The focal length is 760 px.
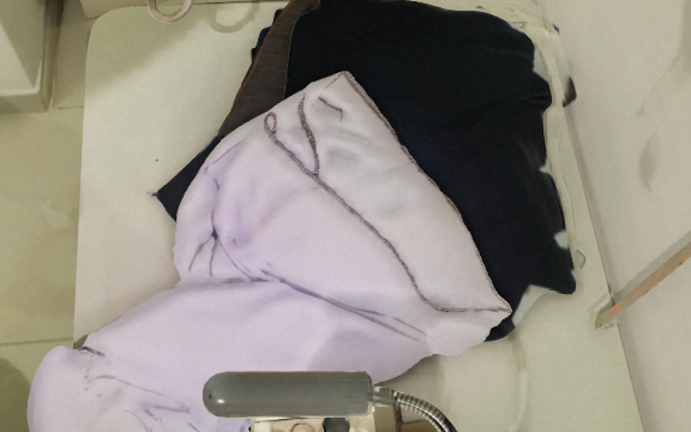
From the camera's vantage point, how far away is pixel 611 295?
747 millimetres

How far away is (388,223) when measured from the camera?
663mm

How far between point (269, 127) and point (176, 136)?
0.123 metres

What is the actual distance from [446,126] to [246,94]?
0.654ft

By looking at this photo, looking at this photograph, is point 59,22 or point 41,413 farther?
point 59,22

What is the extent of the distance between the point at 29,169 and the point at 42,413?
1.100 m

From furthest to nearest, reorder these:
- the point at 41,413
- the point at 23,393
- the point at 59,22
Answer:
the point at 59,22 → the point at 23,393 → the point at 41,413

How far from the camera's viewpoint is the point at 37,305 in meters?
1.479

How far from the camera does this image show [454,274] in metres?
0.669

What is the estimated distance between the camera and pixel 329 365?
0.661 meters

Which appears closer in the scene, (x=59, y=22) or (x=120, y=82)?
(x=120, y=82)

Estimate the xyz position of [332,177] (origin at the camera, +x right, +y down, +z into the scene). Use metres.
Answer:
(-0.011, -0.035, 0.674)

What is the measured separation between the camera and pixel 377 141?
0.693 m

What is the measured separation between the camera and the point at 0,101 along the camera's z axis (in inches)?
63.07

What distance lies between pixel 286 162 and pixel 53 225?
1035 mm

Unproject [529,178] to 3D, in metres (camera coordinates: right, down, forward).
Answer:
(0.171, -0.035, 0.716)

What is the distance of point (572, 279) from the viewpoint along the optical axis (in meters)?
0.730
